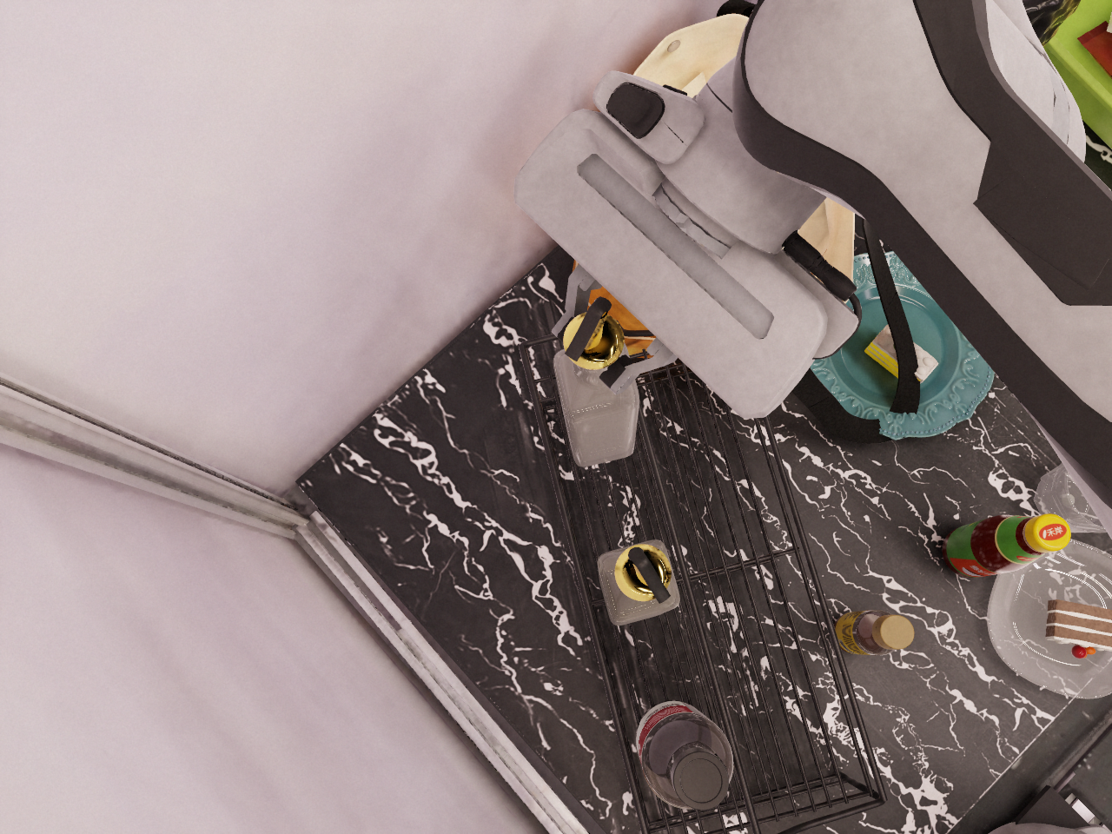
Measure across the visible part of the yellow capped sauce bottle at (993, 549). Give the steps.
True size ≈ 5.0 cm
Opposite edges: (984, 519), (1000, 573)
Size in the image = √((1000 − 984)² + (573 − 519)²) = 56 px
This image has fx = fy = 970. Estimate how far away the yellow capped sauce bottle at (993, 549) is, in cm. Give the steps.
Depth = focal length × true size ÷ size in the image = 970 × 5.0 ÷ 56 = 86.6 cm
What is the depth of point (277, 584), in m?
0.882
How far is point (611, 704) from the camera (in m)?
0.729
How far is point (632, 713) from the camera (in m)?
0.964
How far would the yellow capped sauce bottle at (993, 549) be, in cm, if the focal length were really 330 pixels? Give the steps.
Depth = focal length × true size ÷ size in the image = 330 × 5.0 ÷ 56 = 29.5 cm
